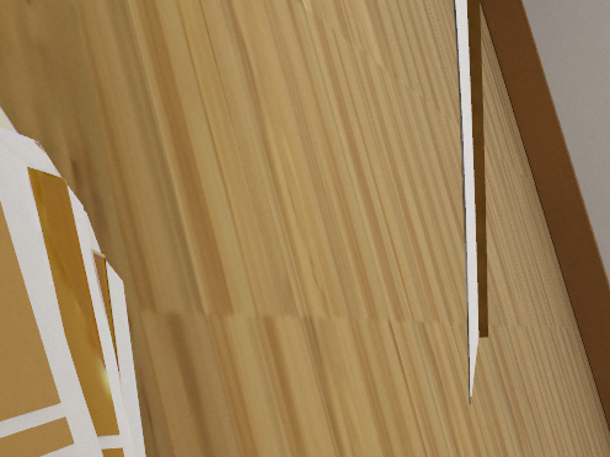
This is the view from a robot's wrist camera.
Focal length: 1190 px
far object the spot at (272, 313) vs the spot at (385, 365) ... The spot at (385, 365).
further back: the spot at (421, 42) or the spot at (309, 327) ... The spot at (421, 42).
the spot at (432, 121) distance from viewpoint ... 1481 millimeters.
the spot at (36, 116) depth from viewpoint ... 556 millimeters.
distance from camera to the spot at (587, 452) ... 1857 millimeters.
dist the spot at (432, 121) to the spot at (421, 42) ... 151 millimeters.
range the spot at (385, 365) to the spot at (272, 313) ... 225 millimeters.
